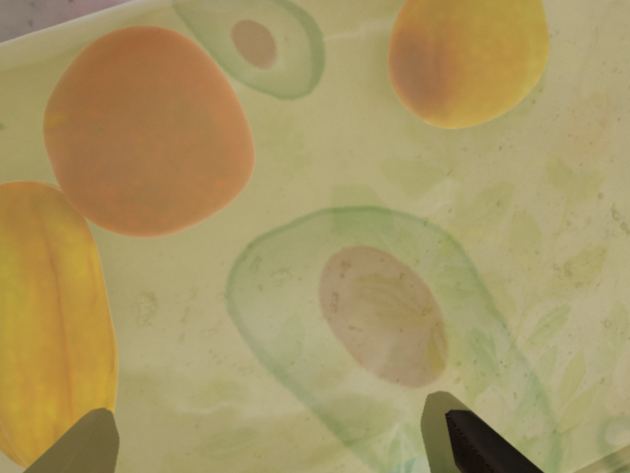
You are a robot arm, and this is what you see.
Tell me the distance from the viewpoint to the spot at pixel column 468, row 450. A rough figure will do. Tell me briefly.
Estimated at 8 cm.
Could you estimate how far the spot at pixel column 15, row 26 is from the camera? A rough figure will do. Tell me briefly.
15 cm from the camera.
Now determine: the spot at pixel column 485, row 434 or the spot at pixel column 50, row 20, which is farther from the camera? Answer in a sentence.
The spot at pixel column 50, row 20 is the more distant one.
Work out how far the spot at pixel column 457, row 430 is from the camera's viewpoint. A rough figure will do. Answer in a sentence.
It's roughly 8 cm from the lens.
